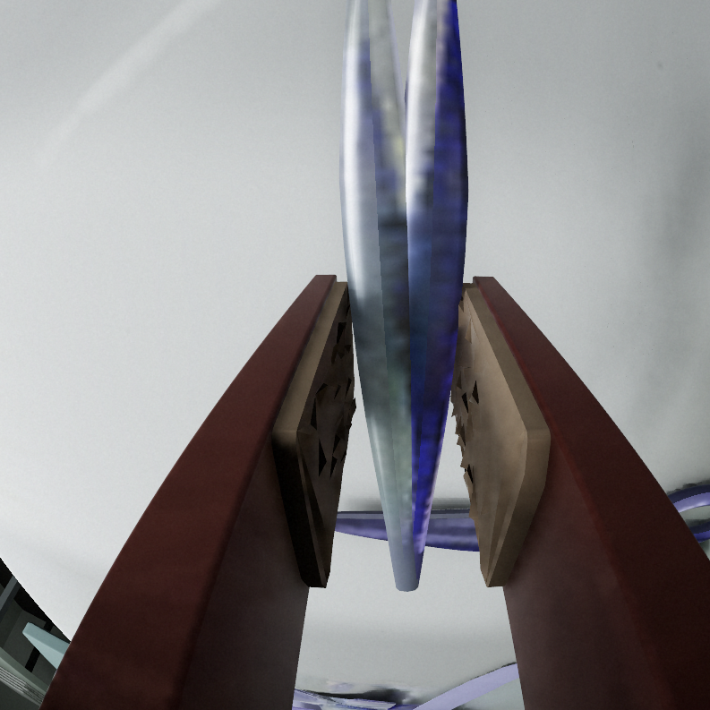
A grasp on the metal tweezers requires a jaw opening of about 1.7 cm.
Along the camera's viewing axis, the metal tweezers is 5.2 cm out.
